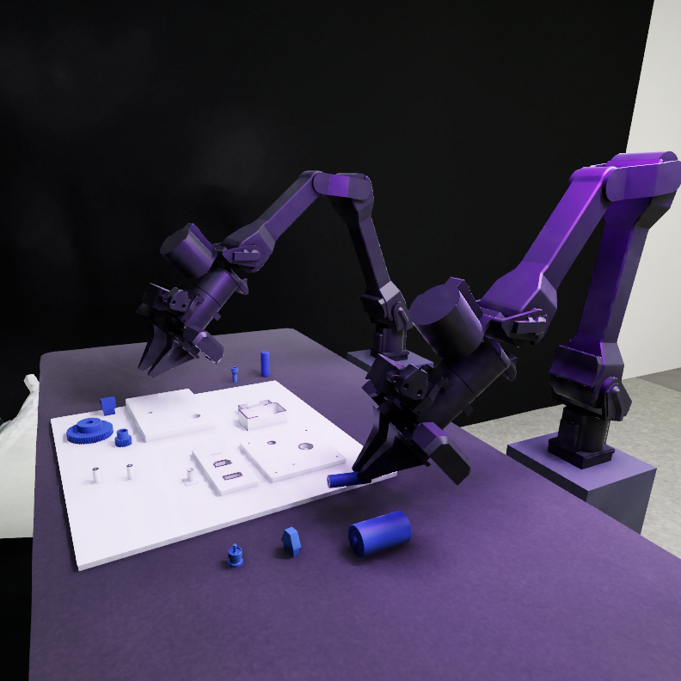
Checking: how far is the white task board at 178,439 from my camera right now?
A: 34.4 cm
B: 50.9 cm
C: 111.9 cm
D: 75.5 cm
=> D
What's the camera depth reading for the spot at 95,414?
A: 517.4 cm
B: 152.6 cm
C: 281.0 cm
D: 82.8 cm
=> D
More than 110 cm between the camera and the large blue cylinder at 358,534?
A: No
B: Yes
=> A
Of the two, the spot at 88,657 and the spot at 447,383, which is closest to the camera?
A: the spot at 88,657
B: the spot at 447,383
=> A
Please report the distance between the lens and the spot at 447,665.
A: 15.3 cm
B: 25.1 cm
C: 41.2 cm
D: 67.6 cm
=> C
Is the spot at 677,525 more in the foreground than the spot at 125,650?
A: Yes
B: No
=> B
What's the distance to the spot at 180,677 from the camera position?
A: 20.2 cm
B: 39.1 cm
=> B
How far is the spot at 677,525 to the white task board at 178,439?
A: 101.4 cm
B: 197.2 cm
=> B
